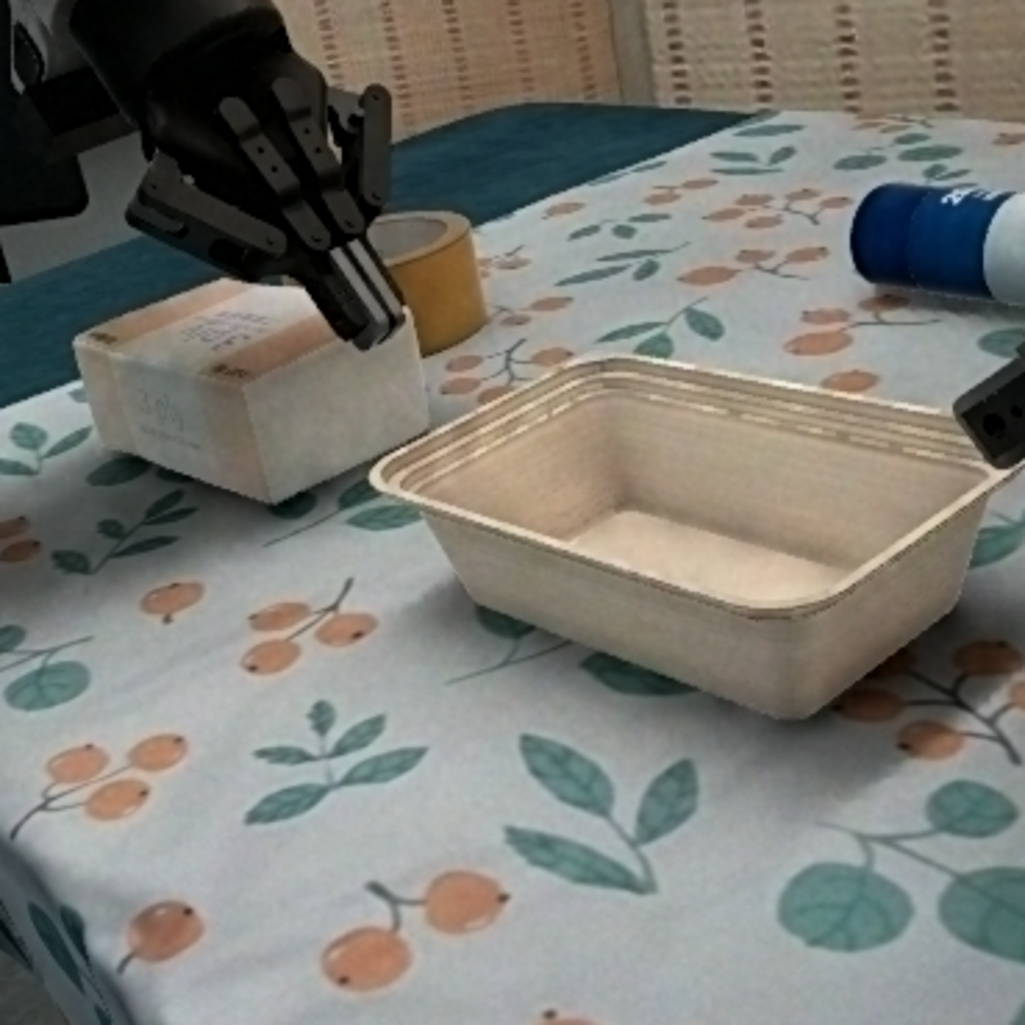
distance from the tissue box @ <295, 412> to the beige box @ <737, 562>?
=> roughly 200 millimeters
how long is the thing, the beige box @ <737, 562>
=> roughly 177 millimeters
